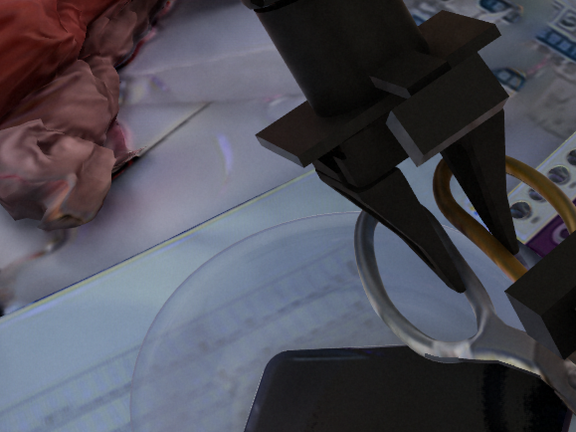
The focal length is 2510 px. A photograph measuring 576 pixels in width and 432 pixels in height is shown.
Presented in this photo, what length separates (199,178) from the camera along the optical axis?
1291mm

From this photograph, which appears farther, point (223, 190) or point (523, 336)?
point (223, 190)

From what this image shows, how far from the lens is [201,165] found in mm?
1295

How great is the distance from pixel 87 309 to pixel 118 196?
0.07m

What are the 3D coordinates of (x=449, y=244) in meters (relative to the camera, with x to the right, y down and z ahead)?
(0.072, 0.013, 1.115)

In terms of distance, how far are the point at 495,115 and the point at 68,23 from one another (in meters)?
0.30

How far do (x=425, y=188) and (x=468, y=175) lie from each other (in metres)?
0.14

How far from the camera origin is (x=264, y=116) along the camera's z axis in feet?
4.28

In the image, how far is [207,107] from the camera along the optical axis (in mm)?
1313

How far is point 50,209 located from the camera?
1.26 metres

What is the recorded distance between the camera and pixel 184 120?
131.1 centimetres

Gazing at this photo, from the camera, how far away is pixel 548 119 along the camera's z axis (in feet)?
4.16

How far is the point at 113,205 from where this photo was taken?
1.29m

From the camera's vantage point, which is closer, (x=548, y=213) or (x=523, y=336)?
(x=523, y=336)

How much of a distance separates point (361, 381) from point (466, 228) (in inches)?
3.94

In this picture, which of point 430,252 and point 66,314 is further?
point 66,314

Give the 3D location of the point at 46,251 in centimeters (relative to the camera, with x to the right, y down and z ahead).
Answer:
(-12.4, 1.8, 128.7)

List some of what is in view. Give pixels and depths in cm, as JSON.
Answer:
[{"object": "dusty pink twisted skein", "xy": [53, 132], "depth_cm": 126.5}]
